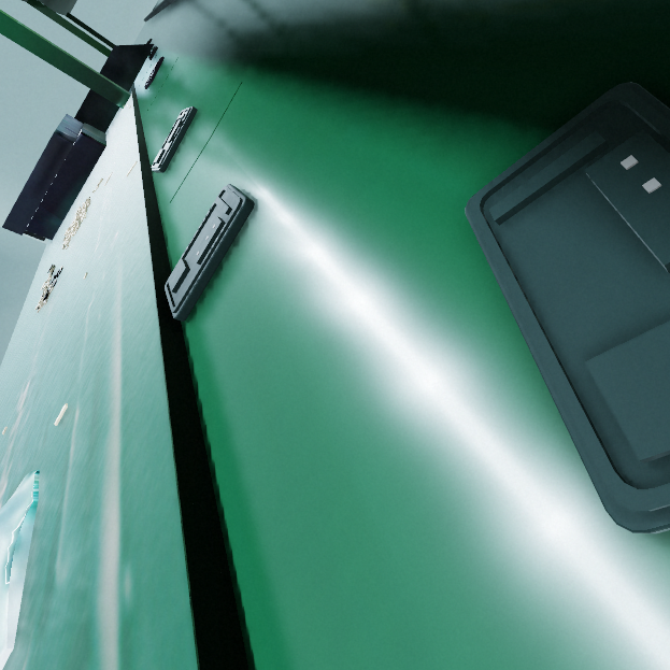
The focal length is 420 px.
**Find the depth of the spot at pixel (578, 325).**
6.5 centimeters

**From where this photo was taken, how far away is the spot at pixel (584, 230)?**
6.8 centimeters

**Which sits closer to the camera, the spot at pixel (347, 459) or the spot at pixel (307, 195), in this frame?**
the spot at pixel (347, 459)

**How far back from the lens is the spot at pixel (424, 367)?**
9.4 centimeters

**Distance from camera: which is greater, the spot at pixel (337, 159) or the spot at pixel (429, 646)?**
the spot at pixel (337, 159)

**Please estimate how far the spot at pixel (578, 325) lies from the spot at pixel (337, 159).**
11.9 centimeters

